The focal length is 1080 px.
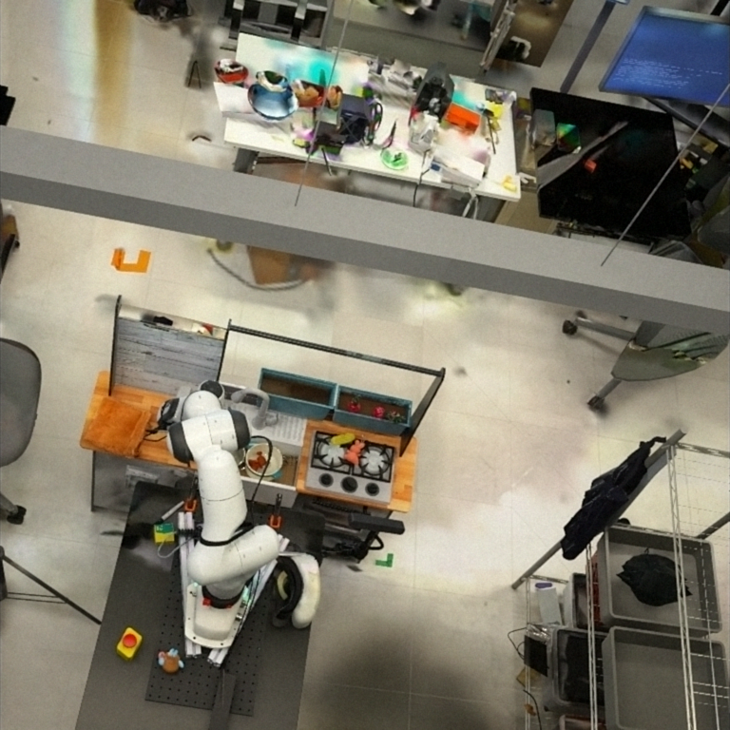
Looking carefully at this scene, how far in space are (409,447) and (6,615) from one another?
59.64 inches

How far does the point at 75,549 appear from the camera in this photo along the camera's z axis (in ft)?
12.822

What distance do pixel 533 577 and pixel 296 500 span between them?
1.044 meters

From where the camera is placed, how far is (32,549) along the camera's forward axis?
12.706 ft

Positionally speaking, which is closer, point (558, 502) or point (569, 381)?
point (558, 502)

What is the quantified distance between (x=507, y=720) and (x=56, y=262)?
2.560 m

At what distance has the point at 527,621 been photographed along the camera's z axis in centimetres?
404.6

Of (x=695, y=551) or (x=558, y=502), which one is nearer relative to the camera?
(x=695, y=551)

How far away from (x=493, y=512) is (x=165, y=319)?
5.750 ft

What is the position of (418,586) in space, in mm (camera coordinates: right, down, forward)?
(206, 852, 4139)

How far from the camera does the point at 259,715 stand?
305.8 centimetres

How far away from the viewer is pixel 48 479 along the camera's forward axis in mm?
4018

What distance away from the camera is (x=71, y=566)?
3.876m

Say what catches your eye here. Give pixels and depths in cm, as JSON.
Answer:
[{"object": "teal planter box", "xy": [295, 393], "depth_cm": 363.4}, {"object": "orange folded towel", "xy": [117, 433], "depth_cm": 353.0}]

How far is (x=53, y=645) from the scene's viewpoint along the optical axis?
3.723m

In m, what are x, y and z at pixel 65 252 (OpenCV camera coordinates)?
(-1.261, -0.474, 4.533)

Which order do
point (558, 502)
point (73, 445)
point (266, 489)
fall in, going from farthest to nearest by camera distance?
point (558, 502) → point (73, 445) → point (266, 489)

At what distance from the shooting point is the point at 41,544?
3890 millimetres
